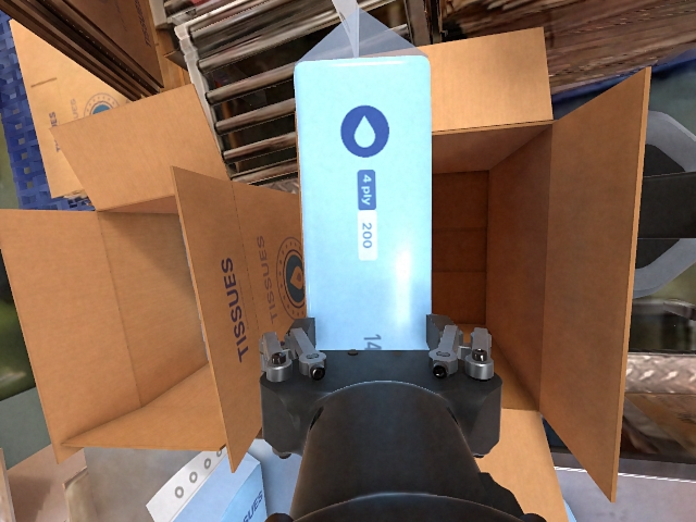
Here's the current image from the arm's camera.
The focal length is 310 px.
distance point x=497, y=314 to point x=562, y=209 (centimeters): 32.1
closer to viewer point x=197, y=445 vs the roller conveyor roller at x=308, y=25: point x=197, y=445
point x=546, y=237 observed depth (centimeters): 36.4
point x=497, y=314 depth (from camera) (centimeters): 59.9
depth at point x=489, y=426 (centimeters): 10.9
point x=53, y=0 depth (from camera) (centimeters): 58.0
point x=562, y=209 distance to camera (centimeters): 32.8
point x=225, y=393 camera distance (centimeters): 35.8
